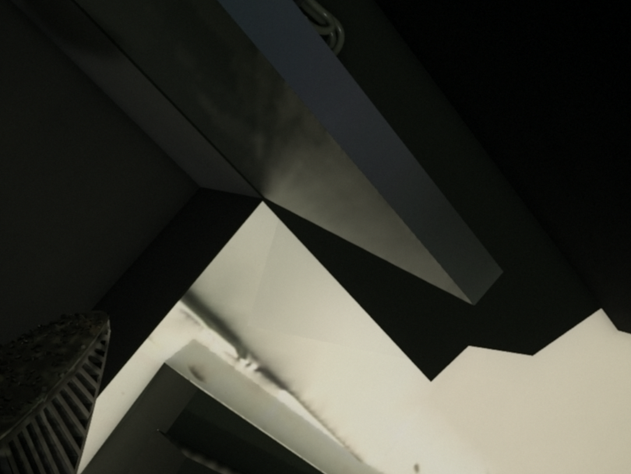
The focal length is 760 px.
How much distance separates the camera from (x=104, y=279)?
0.589m

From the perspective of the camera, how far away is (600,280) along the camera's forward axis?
0.835m

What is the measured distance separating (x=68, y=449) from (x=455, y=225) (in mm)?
185

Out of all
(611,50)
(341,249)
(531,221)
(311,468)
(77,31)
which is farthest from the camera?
(531,221)

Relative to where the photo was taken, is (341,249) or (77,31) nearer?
(77,31)

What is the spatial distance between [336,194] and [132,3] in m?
0.121

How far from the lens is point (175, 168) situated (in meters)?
0.606

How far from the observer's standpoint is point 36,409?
142 mm

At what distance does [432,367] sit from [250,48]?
566 mm

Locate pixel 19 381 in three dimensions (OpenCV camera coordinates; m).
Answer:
(-0.057, 0.028, 0.152)

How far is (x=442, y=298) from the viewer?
2.511 feet

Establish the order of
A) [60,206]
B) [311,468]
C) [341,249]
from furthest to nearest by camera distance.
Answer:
[341,249], [311,468], [60,206]

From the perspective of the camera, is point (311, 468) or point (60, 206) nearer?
point (60, 206)

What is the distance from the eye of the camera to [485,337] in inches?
31.64

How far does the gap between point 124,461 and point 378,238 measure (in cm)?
31.9

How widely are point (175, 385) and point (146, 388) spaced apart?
41 mm

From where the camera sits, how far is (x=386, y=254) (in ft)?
1.207

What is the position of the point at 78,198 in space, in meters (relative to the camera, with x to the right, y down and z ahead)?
(-0.172, -0.028, 0.572)

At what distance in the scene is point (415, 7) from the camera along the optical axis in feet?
2.113

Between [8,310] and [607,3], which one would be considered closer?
[607,3]

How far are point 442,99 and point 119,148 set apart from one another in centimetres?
31.4

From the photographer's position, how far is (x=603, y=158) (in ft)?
2.107

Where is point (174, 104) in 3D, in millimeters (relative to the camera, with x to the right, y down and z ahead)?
(-88, -83, 486)
